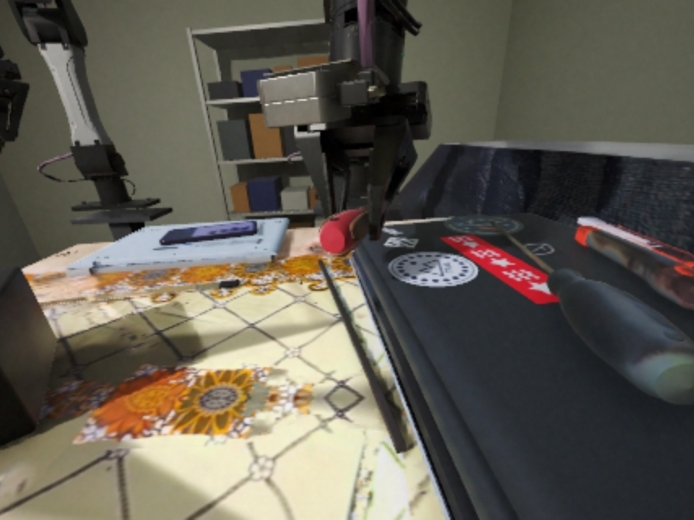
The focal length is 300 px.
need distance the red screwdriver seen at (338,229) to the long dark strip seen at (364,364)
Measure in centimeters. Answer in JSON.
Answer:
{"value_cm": 11.4}
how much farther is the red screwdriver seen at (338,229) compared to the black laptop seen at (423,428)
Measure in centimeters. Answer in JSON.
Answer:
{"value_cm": 2.8}
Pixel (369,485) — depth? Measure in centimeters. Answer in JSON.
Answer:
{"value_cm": 16.2}
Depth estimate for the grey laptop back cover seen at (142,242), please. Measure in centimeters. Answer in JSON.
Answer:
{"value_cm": 51.4}
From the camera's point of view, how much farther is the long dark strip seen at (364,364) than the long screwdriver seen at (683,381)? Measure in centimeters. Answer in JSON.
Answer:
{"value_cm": 12.2}
